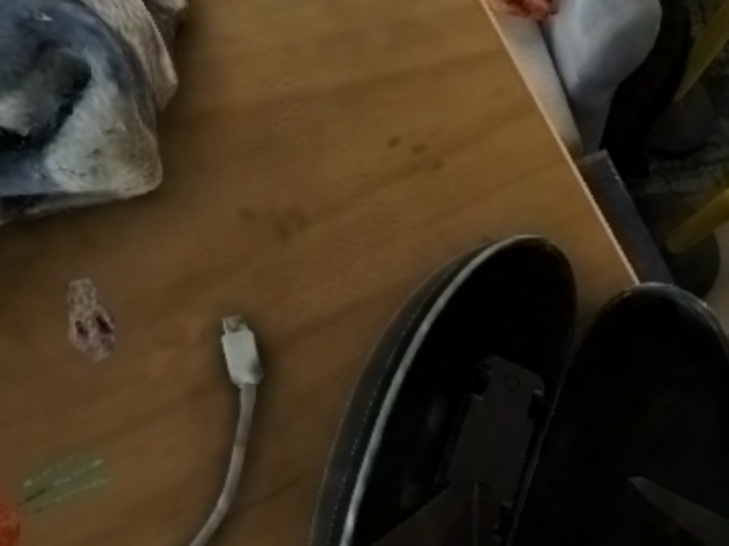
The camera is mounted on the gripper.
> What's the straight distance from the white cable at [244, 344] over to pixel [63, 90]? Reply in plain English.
About 0.081 meters.
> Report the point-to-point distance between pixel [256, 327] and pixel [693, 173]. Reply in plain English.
They're about 1.474 meters apart.
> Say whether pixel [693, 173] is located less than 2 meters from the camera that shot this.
yes
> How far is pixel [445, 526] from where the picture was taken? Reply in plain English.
I'd estimate 0.071 meters.
